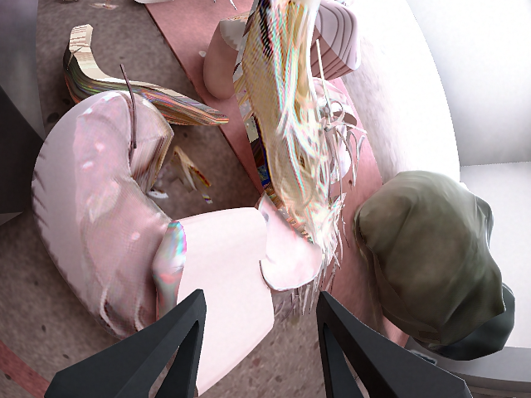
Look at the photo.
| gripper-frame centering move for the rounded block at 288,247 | Right by 0.037 m and down by 0.118 m |
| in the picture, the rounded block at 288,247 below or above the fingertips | Above |
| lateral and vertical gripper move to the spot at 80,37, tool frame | Left by 0.236 m and up by 0.209 m |
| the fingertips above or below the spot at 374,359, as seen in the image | Above |
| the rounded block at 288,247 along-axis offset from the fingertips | 0.222 m |
